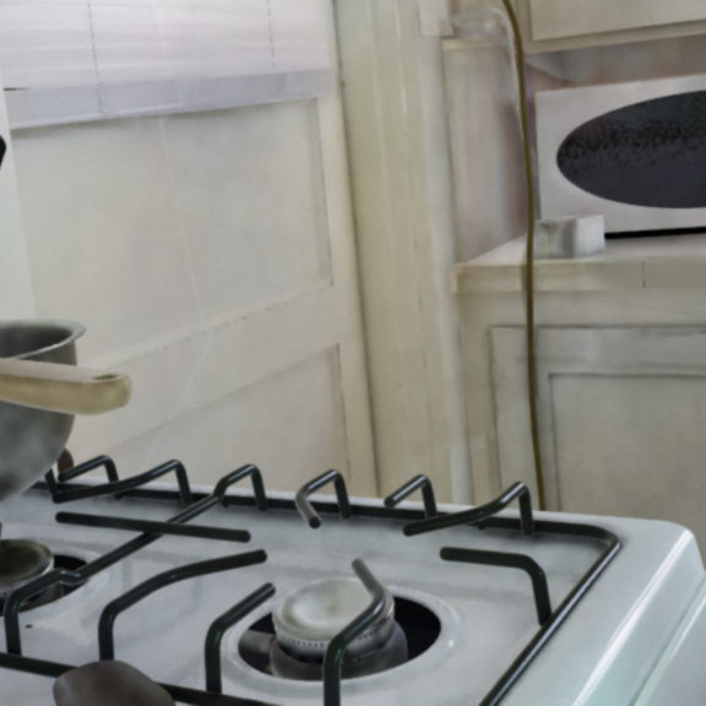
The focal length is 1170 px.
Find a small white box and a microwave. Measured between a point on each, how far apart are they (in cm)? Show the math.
Small white box: at (557, 231), depth ~ 180.4 cm
Microwave: at (586, 141), depth ~ 191.2 cm
Gap across the image ~ 17.2 cm
Depth gap = 191.2 - 180.4 = 10.8 cm
Straight-line distance = sqrt(gap across the image**2 + depth gap**2) = sqrt(17.2**2 + 10.8**2) = 20.3 cm
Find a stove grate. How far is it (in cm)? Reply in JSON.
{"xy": [208, 500], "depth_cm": 67.5}
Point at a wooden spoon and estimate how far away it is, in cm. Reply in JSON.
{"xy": [69, 394], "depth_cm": 39.8}
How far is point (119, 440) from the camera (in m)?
1.362
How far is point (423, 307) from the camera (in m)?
1.831
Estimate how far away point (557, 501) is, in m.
1.872
